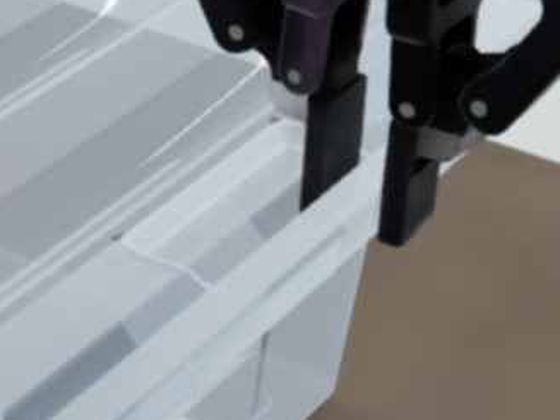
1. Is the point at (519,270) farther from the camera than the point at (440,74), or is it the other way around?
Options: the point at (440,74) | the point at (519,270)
the point at (519,270)
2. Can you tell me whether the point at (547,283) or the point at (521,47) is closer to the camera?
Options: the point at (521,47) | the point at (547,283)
the point at (521,47)
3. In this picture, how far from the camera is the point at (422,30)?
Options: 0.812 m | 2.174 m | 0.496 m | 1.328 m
0.496 m
